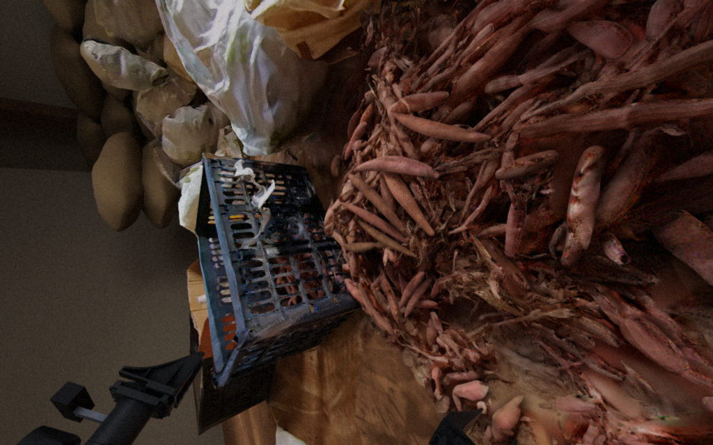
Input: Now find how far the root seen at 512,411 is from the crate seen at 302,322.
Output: Just about 35.3 centimeters.
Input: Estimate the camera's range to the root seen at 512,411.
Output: The root seen at 512,411 sits about 34.7 centimeters away.
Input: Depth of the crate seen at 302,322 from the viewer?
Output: Maybe 48.3 centimeters.
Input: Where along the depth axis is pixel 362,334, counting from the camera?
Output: Around 62.3 centimeters.
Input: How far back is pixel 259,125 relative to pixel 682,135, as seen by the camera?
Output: Depth difference is 40.6 centimeters.
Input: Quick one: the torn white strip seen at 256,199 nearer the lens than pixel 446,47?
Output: nope
